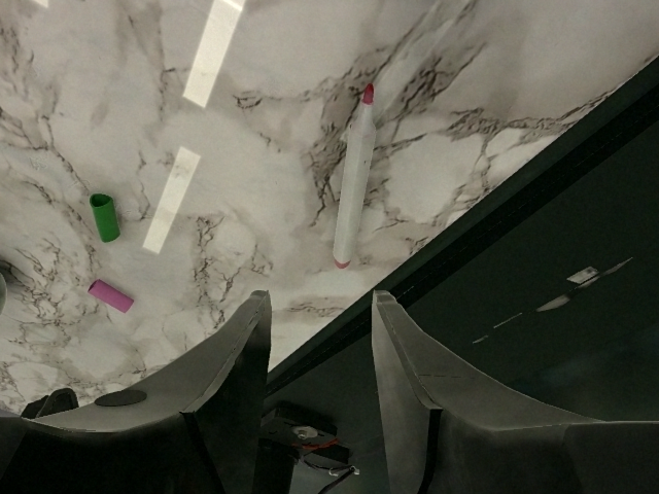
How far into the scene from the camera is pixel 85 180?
0.24 meters

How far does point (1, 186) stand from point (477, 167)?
27.5 centimetres

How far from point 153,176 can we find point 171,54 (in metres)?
0.07

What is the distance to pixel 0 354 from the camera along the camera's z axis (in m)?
0.44

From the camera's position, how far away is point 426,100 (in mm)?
183

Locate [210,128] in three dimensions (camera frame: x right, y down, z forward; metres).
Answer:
(-0.058, -0.058, 0.207)

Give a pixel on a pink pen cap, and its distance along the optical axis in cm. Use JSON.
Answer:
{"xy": [124, 305], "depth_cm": 32.1}

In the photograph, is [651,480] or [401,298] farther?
[401,298]

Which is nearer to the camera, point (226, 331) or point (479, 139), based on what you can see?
point (226, 331)

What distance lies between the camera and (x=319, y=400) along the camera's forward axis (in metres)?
0.42

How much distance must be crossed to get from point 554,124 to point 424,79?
60 mm

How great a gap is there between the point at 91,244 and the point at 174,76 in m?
0.15

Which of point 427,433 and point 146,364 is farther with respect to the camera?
point 146,364

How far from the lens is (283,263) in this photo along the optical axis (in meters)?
0.28

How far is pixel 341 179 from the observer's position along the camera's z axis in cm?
22.0

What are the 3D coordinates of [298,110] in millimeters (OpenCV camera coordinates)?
(-14, -63, 194)

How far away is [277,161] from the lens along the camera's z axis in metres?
0.22

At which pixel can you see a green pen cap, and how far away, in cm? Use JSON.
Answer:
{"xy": [105, 216], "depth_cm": 25.0}

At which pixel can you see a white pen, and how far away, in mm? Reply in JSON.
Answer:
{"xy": [349, 223], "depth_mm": 225}

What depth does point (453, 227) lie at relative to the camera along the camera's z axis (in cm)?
25.0
